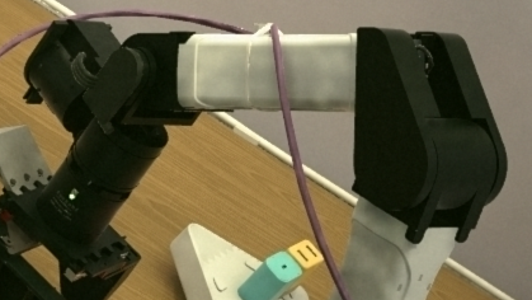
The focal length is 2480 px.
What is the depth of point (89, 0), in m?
2.58
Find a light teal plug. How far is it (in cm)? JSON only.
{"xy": [260, 295], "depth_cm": 215.6}
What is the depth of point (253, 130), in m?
2.55
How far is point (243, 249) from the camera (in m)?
2.32
